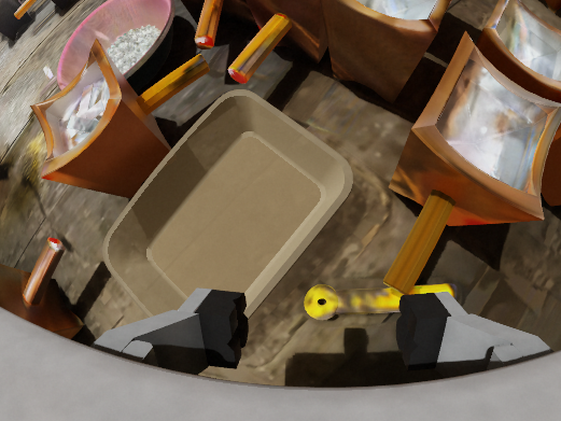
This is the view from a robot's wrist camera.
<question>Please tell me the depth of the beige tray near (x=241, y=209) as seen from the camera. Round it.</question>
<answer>The distance from the camera to the beige tray near (x=241, y=209) is 28 cm.</answer>
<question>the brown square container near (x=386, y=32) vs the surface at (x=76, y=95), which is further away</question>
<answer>Of the brown square container near (x=386, y=32) and the surface at (x=76, y=95), the more remote from the camera is the surface at (x=76, y=95).</answer>
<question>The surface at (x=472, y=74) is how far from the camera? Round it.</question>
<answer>Along the camera's viewing axis, the surface at (x=472, y=74) is 16 cm out.</answer>
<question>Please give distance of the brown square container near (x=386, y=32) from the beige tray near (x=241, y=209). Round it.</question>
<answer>The distance separating the brown square container near (x=386, y=32) and the beige tray near (x=241, y=209) is roughly 19 cm.</answer>
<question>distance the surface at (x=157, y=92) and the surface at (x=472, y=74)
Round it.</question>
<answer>The direct distance between the surface at (x=157, y=92) and the surface at (x=472, y=74) works out to 26 cm.</answer>
